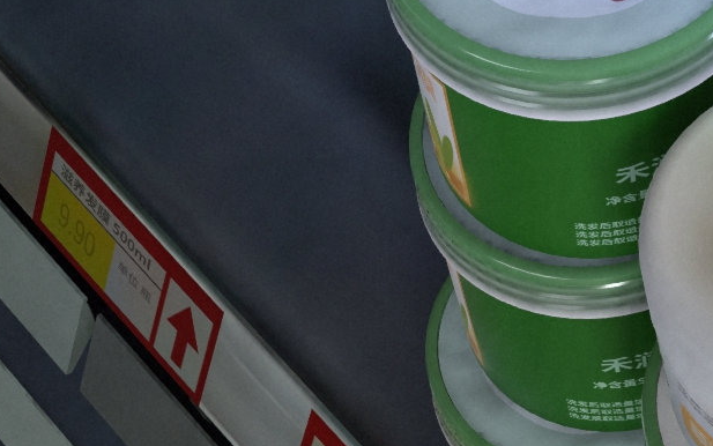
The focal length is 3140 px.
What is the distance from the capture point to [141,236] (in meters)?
1.082

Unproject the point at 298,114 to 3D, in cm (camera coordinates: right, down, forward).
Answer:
(-2.0, -3.8, 109.7)

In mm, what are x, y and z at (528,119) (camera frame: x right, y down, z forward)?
(42, -25, 767)

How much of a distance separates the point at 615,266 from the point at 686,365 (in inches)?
3.76

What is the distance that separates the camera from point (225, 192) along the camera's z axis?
1082mm

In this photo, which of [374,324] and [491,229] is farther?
[374,324]

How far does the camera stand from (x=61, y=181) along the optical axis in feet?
3.656

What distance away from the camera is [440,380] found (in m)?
0.918

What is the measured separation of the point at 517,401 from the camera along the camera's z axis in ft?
2.965

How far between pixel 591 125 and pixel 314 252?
308 millimetres

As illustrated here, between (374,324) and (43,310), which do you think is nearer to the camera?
(374,324)

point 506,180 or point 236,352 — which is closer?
point 506,180

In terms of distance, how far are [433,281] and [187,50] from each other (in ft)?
0.452

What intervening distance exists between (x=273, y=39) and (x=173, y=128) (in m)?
0.050

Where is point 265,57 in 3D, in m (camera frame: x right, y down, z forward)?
(-0.032, -0.059, 1.113)

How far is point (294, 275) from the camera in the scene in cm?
105.9

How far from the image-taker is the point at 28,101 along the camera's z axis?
1.119 m

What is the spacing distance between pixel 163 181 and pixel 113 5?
8.3cm

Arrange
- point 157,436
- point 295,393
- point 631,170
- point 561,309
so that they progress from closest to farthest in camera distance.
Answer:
point 631,170 < point 561,309 < point 295,393 < point 157,436

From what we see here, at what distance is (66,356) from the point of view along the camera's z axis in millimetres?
1442

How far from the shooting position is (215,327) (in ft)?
3.479

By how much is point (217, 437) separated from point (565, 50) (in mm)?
648

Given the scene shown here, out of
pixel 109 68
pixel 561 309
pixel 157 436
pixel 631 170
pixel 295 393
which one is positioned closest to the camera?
pixel 631 170
